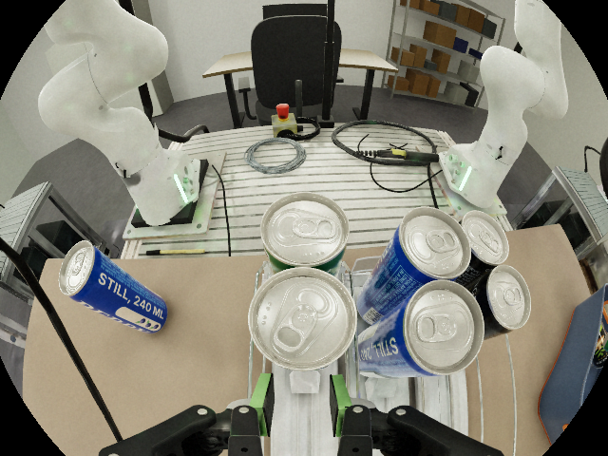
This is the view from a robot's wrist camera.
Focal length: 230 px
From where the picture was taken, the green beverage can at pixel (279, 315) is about 10 centimetres away.
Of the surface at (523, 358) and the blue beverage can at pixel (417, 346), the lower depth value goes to the blue beverage can at pixel (417, 346).
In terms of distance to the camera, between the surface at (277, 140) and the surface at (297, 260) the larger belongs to the surface at (277, 140).
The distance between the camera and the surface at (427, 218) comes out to 13 centimetres.
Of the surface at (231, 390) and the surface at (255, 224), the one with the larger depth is the surface at (255, 224).
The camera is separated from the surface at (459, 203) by 50 centimetres.
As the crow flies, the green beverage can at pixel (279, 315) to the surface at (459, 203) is 58 centimetres.
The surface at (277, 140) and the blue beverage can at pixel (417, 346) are 64 centimetres apart.
